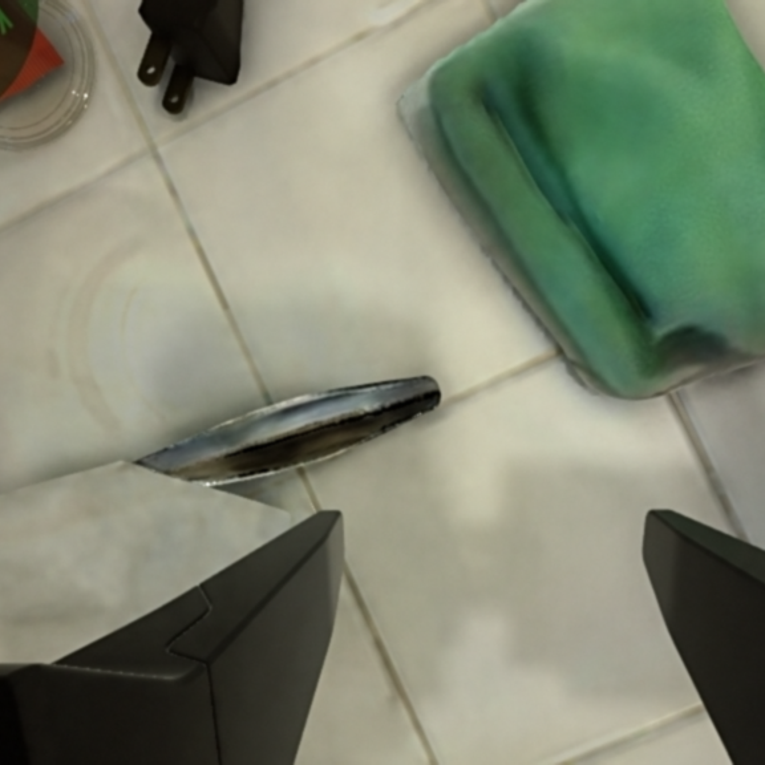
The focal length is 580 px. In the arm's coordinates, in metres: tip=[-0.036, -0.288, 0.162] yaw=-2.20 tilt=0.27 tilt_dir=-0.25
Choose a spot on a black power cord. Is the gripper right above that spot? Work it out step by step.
Black power cord: pixel (205, 48)
Going straight down, the gripper lands at: (495, 477)
Gap right in the picture ≈ -0.080 m
Gap up in the picture ≈ 0.122 m
Picture right, in the arm's axes = (cos(yaw), sin(yaw)) = (cos(-2.20), sin(-2.20)) = (-0.589, -0.808)
Picture up, in the arm's axes = (-sin(yaw), cos(yaw)) = (0.808, -0.589)
Move = gap right * picture right + gap up * picture up = -0.080 * (-0.589, -0.808) + 0.122 * (0.808, -0.589) = (0.146, -0.007) m
Goal = tip + move = (-0.036, -0.288) + (0.146, -0.007) = (0.110, -0.295) m
Length of the move = sqrt(0.146^2 + (-0.007)^2) = 0.146 m
Lined up (within 0.02 m)? 0.146 >= 0.02, so no
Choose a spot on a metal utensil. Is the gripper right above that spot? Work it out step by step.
Metal utensil: pixel (292, 426)
Going straight down, the gripper lands at: (495, 477)
Gap right in the picture ≈ -0.059 m
Gap up in the picture ≈ 0.015 m
Picture right, in the arm's axes = (cos(yaw), sin(yaw)) = (cos(-2.20), sin(-2.20)) = (-0.589, -0.808)
Picture up, in the arm's axes = (-sin(yaw), cos(yaw)) = (0.808, -0.589)
Move = gap right * picture right + gap up * picture up = -0.059 * (-0.589, -0.808) + 0.015 * (0.808, -0.589) = (0.047, 0.039) m
Goal = tip + move = (-0.036, -0.288) + (0.047, 0.039) = (0.011, -0.249) m
Length of the move = sqrt(0.047^2 + 0.039^2) = 0.061 m
Lined up (within 0.02 m)? 0.061 >= 0.02, so no
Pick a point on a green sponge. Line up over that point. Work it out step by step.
Green sponge: pixel (674, 146)
Going straight down, the gripper lands at: (495, 477)
Gap right in the picture ≈ 0.047 m
Gap up in the picture ≈ 0.091 m
Picture right, in the arm's axes = (cos(yaw), sin(yaw)) = (cos(-2.20), sin(-2.20)) = (-0.589, -0.808)
Picture up, in the arm's axes = (-sin(yaw), cos(yaw)) = (0.808, -0.589)
Move = gap right * picture right + gap up * picture up = 0.047 * (-0.589, -0.808) + 0.091 * (0.808, -0.589) = (0.046, -0.092) m
Goal = tip + move = (-0.036, -0.288) + (0.046, -0.092) = (0.010, -0.380) m
Length of the move = sqrt(0.046^2 + (-0.092)^2) = 0.103 m
Lined up to begin with (within 0.02 m)? 0.103 >= 0.02, so no
